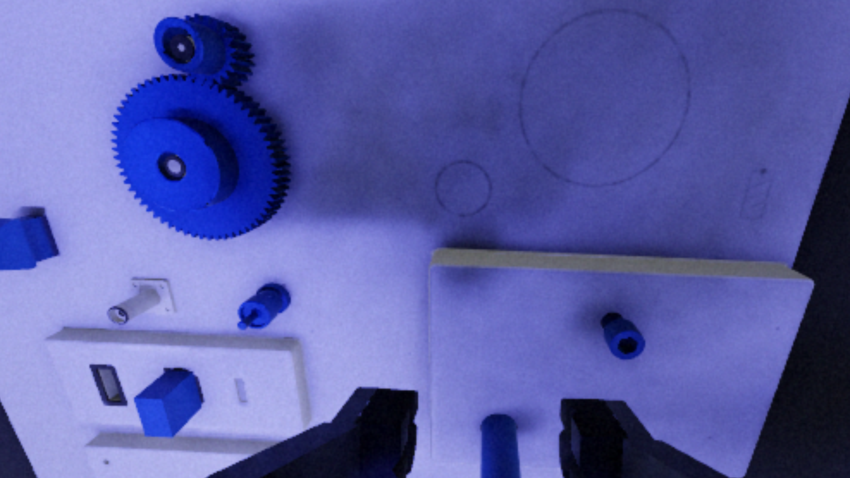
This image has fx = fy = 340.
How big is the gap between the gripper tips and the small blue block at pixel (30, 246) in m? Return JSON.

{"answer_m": 0.202}

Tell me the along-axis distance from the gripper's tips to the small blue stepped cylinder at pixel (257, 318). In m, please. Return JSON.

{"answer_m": 0.054}

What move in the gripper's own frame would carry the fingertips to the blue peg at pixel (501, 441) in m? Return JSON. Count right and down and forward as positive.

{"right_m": 0.006, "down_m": 0.042, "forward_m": 0.055}

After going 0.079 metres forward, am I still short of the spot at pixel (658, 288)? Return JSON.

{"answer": false}

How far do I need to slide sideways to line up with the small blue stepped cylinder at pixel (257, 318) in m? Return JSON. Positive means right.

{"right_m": -0.097}

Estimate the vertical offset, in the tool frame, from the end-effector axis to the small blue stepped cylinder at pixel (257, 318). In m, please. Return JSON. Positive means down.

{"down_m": -0.009}

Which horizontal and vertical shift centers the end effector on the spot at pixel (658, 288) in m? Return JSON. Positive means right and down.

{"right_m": 0.067, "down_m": -0.024}

